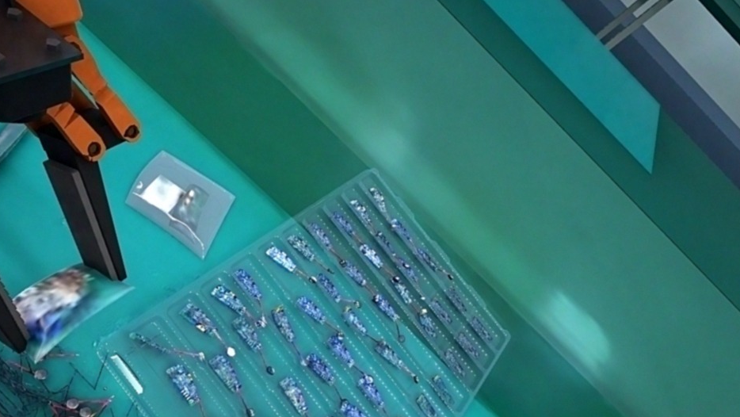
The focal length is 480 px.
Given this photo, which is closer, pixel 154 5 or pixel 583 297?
pixel 154 5

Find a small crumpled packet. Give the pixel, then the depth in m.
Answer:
[49, 303], 0.211 m

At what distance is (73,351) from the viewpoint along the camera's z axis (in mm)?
295

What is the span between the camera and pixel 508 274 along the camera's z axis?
0.561 meters

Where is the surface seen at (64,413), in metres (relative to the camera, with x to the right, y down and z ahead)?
(-0.180, 0.121, 0.279)

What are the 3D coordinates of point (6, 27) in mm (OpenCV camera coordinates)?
(-105, -52, 138)

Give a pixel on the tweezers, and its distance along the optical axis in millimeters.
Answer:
[12, 136], 328 millimeters

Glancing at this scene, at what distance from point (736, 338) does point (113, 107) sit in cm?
95.4

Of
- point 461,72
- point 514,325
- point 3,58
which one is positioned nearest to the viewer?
point 3,58

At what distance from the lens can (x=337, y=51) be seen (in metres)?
0.584

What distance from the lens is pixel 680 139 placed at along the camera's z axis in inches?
43.50

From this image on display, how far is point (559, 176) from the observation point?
73.3 cm

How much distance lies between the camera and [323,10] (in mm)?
607

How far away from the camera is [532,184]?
0.681m

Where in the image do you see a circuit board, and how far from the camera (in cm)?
(199,315), 34.2 cm

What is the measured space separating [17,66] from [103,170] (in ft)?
0.826

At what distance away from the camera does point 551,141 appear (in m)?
0.769

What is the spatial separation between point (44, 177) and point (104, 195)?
0.165m

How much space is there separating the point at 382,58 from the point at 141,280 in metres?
0.419

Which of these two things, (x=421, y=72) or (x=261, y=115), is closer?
(x=261, y=115)
